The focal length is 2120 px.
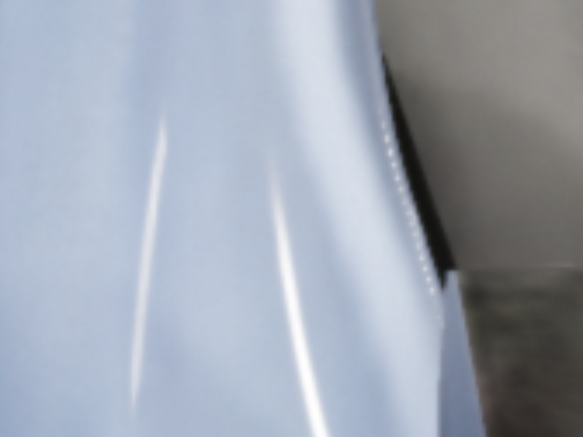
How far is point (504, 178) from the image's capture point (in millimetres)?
360

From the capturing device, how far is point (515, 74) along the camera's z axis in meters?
0.350

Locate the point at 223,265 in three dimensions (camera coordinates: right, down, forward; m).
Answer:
(-0.003, 0.002, 0.103)

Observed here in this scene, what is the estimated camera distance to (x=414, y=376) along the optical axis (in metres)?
0.099

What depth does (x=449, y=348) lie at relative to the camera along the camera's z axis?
0.094 m

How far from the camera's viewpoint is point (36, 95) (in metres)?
0.101

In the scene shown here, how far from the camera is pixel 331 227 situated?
0.102m

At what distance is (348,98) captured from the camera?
0.101 metres

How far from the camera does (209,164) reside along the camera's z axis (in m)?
0.104

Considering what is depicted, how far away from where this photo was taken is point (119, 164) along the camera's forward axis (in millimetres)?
103
